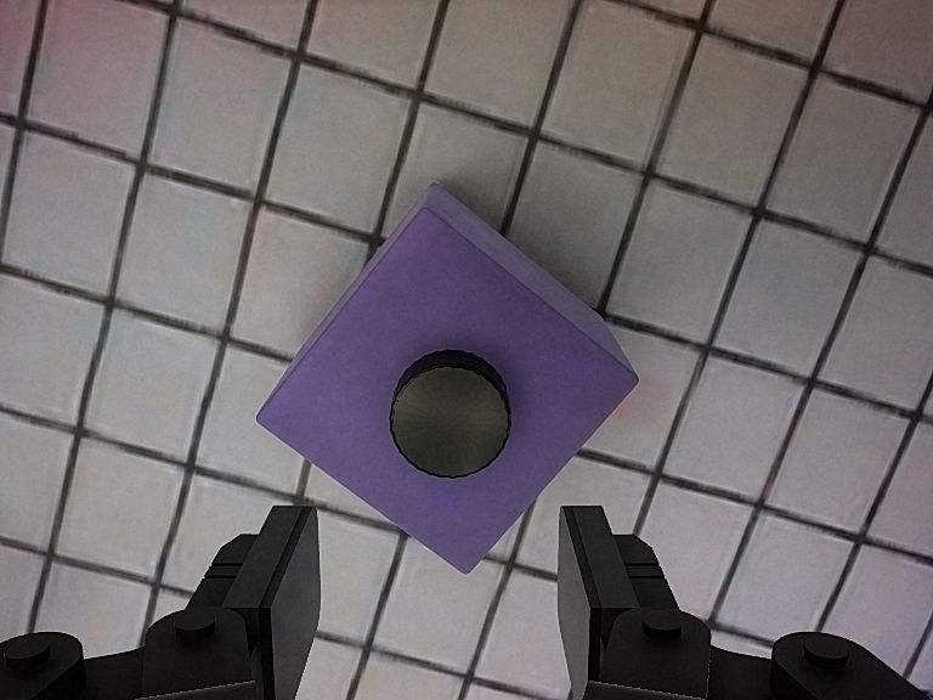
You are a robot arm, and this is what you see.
Input: gripper to pixel <105, 496>: go left or go right?
Output: Looks like left.
Input: gripper to pixel <410, 659>: go left or go right?
Output: Looks like left.
Input: gripper to pixel <28, 343>: go left or go right?
Output: Looks like left.
